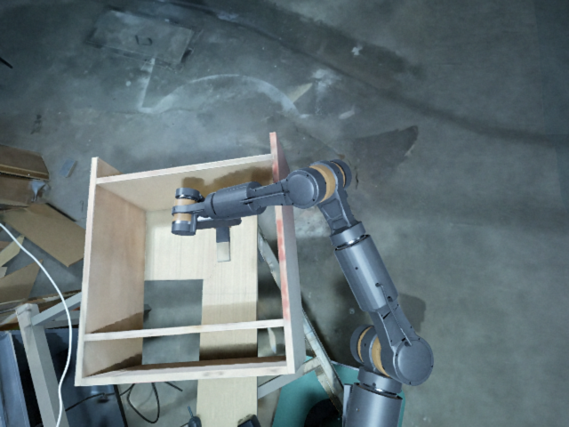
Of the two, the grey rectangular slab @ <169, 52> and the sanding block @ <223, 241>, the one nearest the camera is the sanding block.
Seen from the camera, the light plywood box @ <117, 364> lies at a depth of 40.8 inches.
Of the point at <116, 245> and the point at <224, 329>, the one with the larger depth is the point at <116, 245>.
